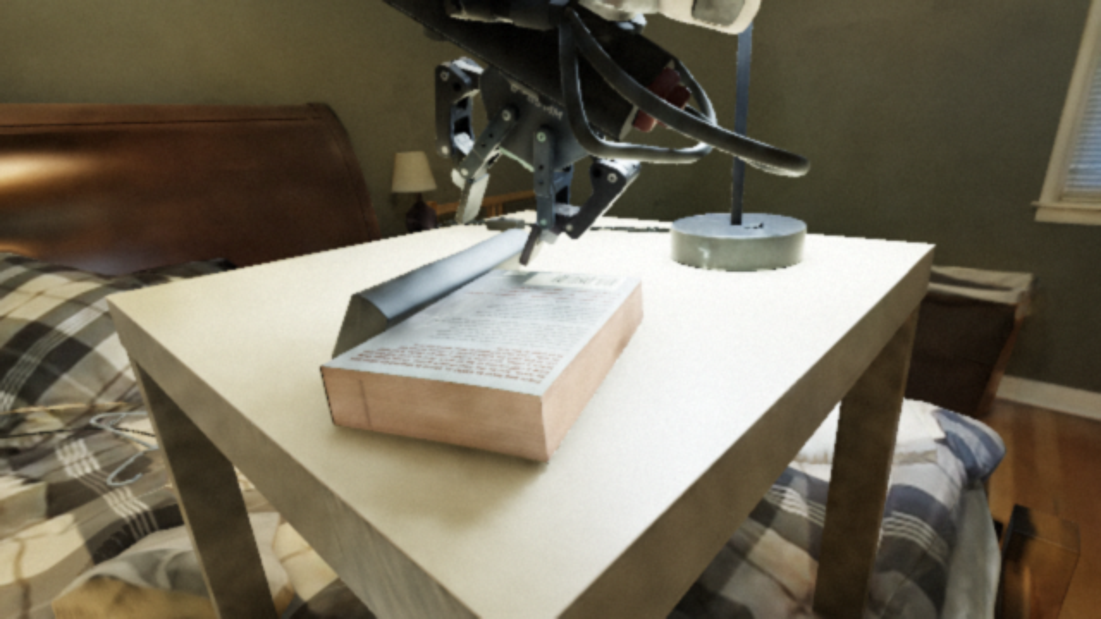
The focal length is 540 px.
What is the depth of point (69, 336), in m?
1.222
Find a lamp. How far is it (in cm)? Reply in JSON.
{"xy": [762, 231], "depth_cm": 46.4}
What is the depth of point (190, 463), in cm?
52.7
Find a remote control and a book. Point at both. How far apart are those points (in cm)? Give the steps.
Remote control: at (393, 301), depth ≈ 28.3 cm
Book: at (498, 377), depth ≈ 21.4 cm
Difference in the image plane ≈ 6.9 cm
Depth difference = 28.3 - 21.4 = 6.9 cm
Total distance = √(difference in the image plane² + depth difference²) = √(6.9² + 6.9²) = 9.8 cm
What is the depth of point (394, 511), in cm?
18.8
